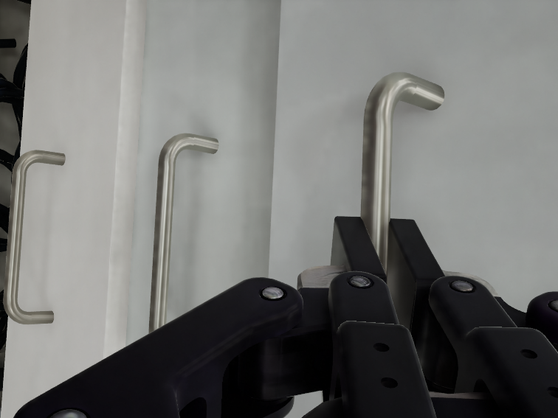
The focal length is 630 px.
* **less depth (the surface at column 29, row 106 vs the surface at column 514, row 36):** the surface at column 514, row 36
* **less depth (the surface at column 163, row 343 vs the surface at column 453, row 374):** the surface at column 163, row 343
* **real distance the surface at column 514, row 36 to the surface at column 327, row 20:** 3 in
